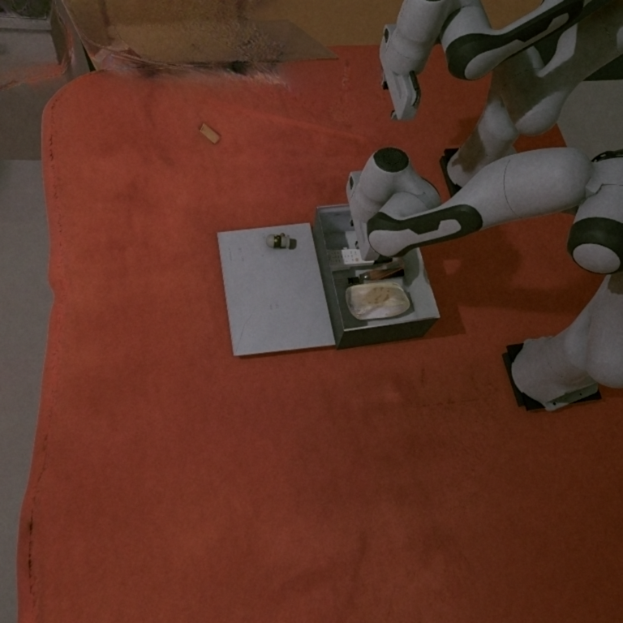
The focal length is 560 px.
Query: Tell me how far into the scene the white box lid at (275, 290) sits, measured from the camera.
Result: 4.6 ft
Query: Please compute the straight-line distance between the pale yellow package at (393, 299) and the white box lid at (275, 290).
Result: 1.0 ft
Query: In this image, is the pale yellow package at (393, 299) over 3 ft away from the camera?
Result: Yes
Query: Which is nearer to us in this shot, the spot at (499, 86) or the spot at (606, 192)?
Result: The spot at (606, 192)
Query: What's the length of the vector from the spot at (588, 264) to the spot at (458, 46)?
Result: 1.6 ft
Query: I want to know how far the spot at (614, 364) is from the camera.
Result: 3.4 ft
